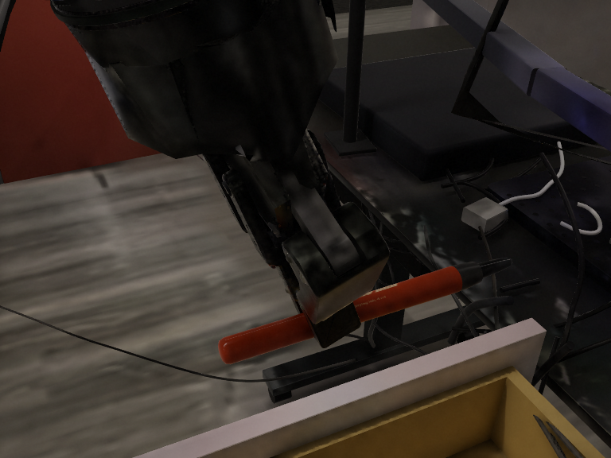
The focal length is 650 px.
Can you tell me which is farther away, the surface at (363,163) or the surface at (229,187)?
surface at (363,163)
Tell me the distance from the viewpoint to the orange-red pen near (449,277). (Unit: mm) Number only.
319
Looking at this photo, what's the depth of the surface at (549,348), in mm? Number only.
636
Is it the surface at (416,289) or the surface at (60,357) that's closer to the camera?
surface at (416,289)
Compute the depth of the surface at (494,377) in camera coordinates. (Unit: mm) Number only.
553
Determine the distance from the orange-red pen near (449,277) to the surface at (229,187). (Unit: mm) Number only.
143
